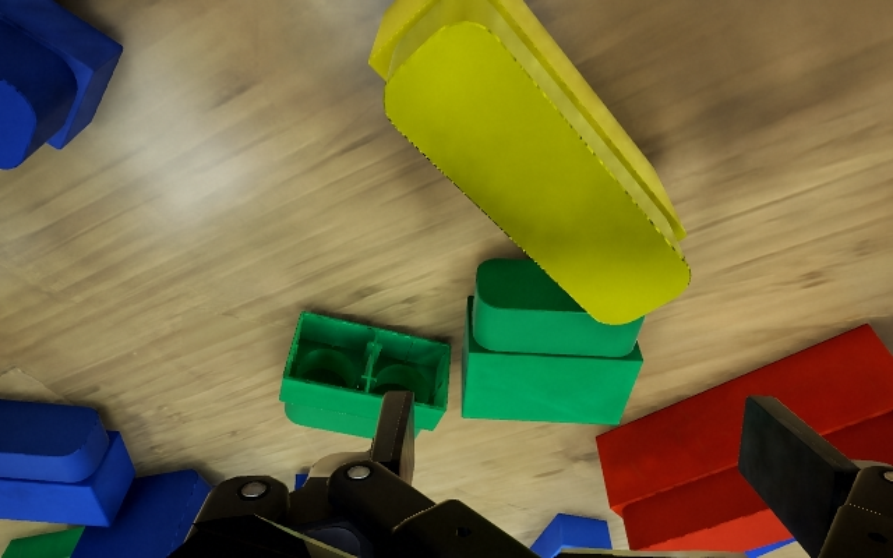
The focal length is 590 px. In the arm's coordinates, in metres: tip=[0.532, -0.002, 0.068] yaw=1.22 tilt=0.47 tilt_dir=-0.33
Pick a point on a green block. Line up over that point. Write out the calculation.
Green block: pixel (320, 373)
Going straight down, the gripper lands at: (553, 315)
Error right in the picture ≈ -0.093 m
Error up in the picture ≈ -0.062 m
Picture right, in the arm's axes = (cos(yaw), sin(yaw)) = (cos(1.22), sin(1.22)) = (0.344, 0.939)
Picture up, in the arm's axes = (-sin(yaw), cos(yaw)) = (-0.939, 0.344)
Move = error right × picture right + error up × picture up = -0.093 × (0.344, 0.939) + (-0.062) × (-0.939, 0.344) = (0.026, -0.109) m
Goal = tip + move = (0.532, -0.002) + (0.026, -0.109) = (0.558, -0.111) m
Length of the move = √(0.026² + (-0.109)²) = 0.112 m
Lined up before the move (within 0.02 m)? 0.112 ≥ 0.02, so no
